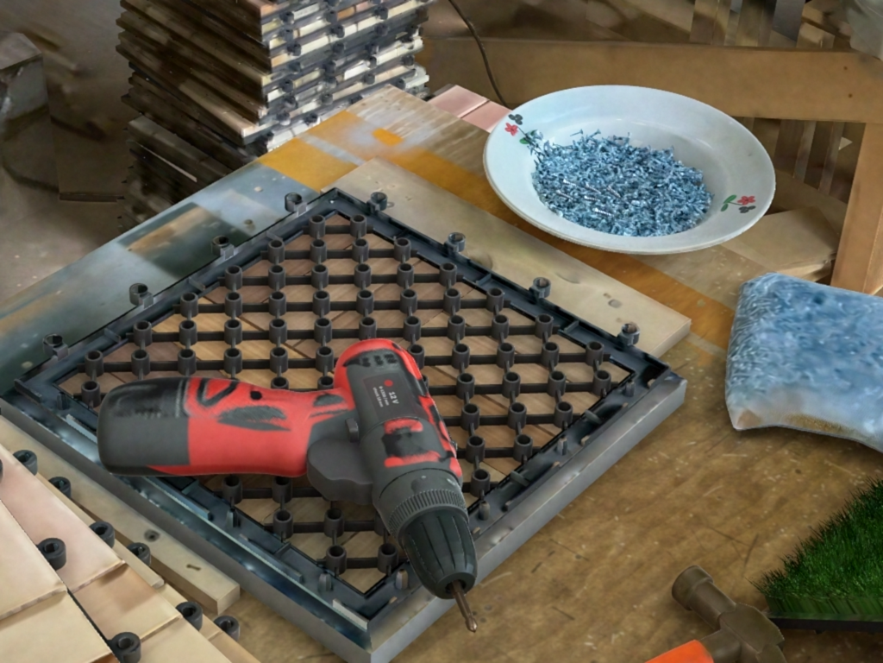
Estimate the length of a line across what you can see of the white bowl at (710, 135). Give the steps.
Actual size ≈ 21.6 cm
Edges: (483, 151), (775, 187)
Size in pixels = √((775 − 483)² + (187 − 151)²) = 294 px
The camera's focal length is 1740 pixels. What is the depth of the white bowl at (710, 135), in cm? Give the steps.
Distance = focal length × actual size / size in pixels = 1740 × 21.6 / 294 = 127.8 cm
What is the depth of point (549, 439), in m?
1.07
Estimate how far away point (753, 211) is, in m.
1.25
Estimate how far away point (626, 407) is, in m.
1.09
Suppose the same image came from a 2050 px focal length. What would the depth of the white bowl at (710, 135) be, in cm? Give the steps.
Distance = focal length × actual size / size in pixels = 2050 × 21.6 / 294 = 150.6 cm
